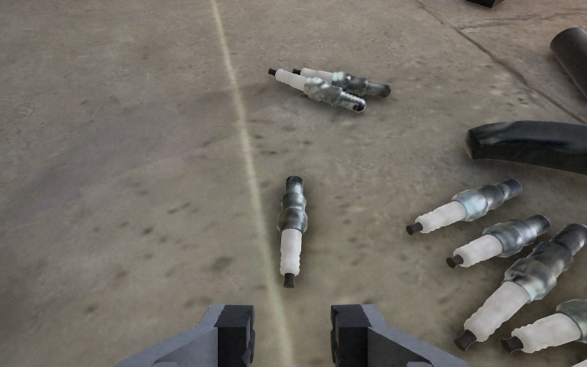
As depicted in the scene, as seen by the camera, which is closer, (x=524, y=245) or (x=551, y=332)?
(x=551, y=332)

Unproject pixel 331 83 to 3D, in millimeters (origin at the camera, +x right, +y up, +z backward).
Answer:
(32, 85, -236)

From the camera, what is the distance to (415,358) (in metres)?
0.07

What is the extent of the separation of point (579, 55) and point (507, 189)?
0.601 feet

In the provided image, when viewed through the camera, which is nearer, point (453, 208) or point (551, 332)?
point (551, 332)

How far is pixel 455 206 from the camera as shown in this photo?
0.16 meters

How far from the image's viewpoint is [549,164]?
6.90 inches

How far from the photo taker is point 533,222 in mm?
154

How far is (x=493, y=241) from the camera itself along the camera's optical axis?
144 mm

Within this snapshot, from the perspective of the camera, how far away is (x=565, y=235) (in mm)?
145

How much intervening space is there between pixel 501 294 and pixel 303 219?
0.10 m

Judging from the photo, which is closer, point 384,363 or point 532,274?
point 384,363

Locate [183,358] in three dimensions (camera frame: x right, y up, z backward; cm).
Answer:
(-2.7, -4.3, -6.9)

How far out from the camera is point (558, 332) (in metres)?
0.12

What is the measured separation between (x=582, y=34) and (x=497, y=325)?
29.2 cm

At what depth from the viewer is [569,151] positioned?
0.540ft
